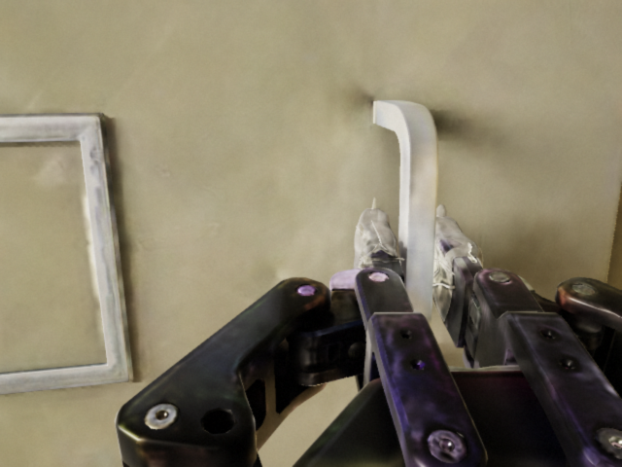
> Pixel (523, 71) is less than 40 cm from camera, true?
yes
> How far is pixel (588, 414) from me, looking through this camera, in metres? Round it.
0.08 m
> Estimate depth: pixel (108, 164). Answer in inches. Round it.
6 in
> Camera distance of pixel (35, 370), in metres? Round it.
0.17 m
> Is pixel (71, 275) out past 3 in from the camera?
yes
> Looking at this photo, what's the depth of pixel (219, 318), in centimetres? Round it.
18 cm
